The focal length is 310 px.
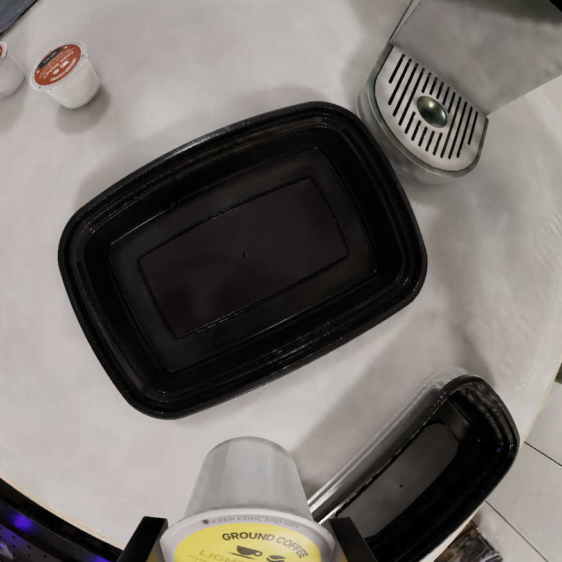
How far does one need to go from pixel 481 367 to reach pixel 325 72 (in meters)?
0.30

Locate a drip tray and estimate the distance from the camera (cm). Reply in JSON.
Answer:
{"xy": [420, 129], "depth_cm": 19.6}

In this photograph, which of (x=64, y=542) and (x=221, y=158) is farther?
(x=64, y=542)

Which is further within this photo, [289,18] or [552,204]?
[552,204]

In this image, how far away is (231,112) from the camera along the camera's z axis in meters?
0.21

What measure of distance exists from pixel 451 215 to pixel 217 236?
19.4cm

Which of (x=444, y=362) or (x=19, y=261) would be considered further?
(x=444, y=362)

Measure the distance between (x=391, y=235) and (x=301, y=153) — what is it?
85 mm

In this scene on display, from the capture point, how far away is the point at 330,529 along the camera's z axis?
63mm

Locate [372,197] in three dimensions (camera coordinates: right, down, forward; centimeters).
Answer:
(6.2, -5.7, 19.8)

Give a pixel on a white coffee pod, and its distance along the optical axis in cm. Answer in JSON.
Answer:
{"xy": [81, 85], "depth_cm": 16.8}

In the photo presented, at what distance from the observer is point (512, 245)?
0.25 m

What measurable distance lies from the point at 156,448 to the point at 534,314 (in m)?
0.39

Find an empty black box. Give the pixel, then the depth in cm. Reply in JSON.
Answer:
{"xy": [309, 256], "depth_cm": 20.8}

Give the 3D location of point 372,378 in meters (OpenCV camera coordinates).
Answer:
(0.073, 0.074, 0.226)

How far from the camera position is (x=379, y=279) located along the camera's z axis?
0.21 meters

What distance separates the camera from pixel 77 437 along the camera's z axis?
0.625 feet

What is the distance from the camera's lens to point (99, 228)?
0.17 m

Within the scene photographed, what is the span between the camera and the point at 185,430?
0.671 ft

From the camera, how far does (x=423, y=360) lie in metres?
0.23
